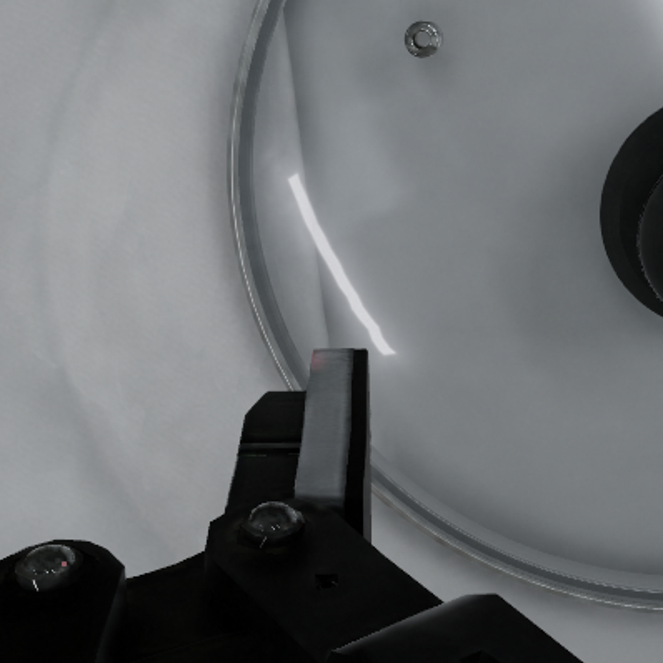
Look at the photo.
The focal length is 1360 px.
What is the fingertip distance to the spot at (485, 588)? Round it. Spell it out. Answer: twenty-four centimetres
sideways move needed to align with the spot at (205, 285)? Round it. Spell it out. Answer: left by eight centimetres
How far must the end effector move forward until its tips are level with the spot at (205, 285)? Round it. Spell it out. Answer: nineteen centimetres
